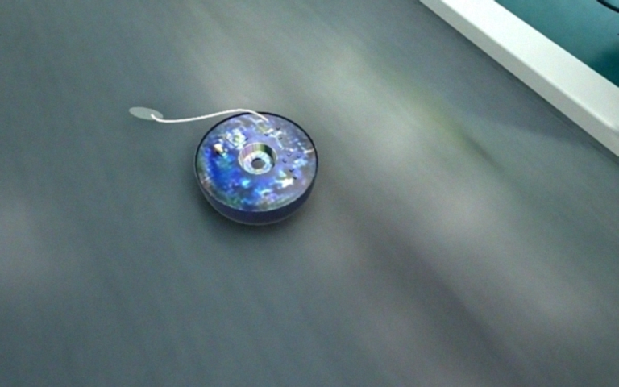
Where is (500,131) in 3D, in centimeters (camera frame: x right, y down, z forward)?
(13.7, -4.5, 21.8)

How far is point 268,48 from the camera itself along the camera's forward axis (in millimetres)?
235

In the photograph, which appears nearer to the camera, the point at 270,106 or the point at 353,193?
the point at 353,193

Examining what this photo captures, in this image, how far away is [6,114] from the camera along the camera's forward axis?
0.594ft

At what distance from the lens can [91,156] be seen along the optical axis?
17.4 cm

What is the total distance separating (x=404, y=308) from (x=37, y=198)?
0.648 feet

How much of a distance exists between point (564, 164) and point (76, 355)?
0.299 meters

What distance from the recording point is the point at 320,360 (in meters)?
0.137

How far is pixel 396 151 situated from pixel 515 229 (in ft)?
0.275

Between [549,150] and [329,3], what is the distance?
215mm

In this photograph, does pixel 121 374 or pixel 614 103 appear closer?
pixel 121 374

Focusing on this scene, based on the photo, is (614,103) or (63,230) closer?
(63,230)

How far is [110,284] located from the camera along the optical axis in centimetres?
14.2

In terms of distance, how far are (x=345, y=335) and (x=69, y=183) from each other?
0.543 ft

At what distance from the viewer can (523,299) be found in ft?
0.525

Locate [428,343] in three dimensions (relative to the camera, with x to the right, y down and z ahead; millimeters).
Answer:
(57, 72, 145)

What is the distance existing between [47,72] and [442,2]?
316 millimetres

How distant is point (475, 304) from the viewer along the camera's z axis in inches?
6.15

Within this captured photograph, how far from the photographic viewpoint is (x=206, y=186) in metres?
0.150

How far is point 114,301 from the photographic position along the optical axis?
0.139 meters

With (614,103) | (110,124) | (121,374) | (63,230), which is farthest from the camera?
(614,103)

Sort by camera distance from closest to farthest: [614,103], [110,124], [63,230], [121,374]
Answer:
[121,374] < [63,230] < [110,124] < [614,103]

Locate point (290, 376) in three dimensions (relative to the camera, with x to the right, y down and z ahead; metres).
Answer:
(-0.008, 0.080, 0.132)
